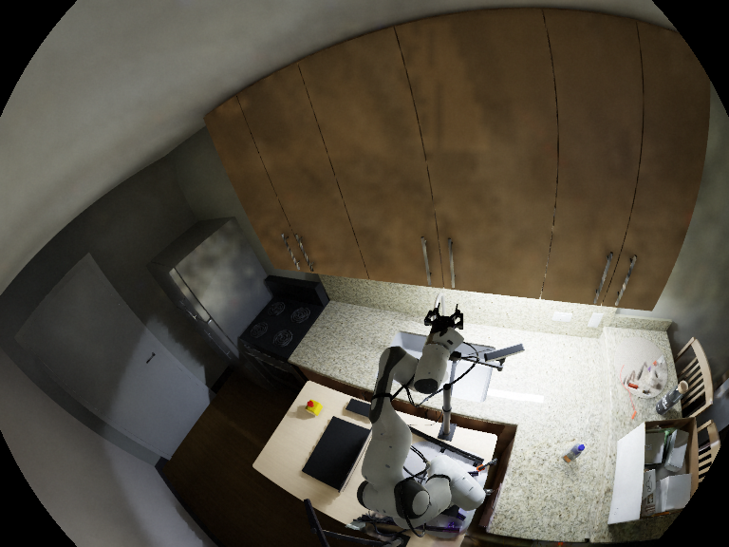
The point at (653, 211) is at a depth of 48.5 centimeters.
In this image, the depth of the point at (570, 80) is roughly 43.1 centimeters.
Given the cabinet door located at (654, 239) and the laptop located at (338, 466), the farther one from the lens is the laptop.
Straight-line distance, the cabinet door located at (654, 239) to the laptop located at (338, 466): 167.5 centimeters.
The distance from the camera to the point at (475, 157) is 71.5 centimeters.
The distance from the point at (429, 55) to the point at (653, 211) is 82.4 centimeters.
